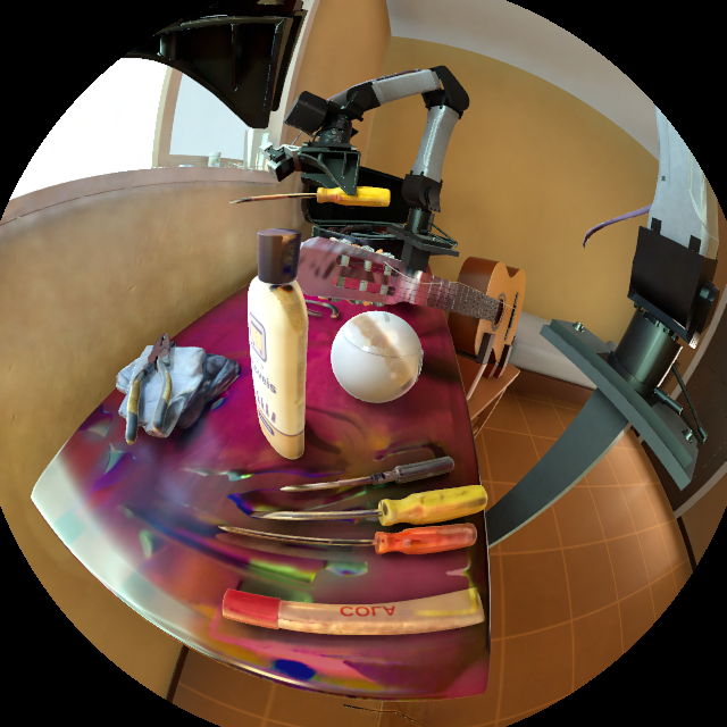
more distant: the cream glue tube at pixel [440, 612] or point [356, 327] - Point [356, 327]
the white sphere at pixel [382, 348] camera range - 0.256 metres
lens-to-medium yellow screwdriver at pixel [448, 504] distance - 0.180 metres
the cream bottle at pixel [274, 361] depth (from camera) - 0.159 metres
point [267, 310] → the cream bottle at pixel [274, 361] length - 0.033 metres
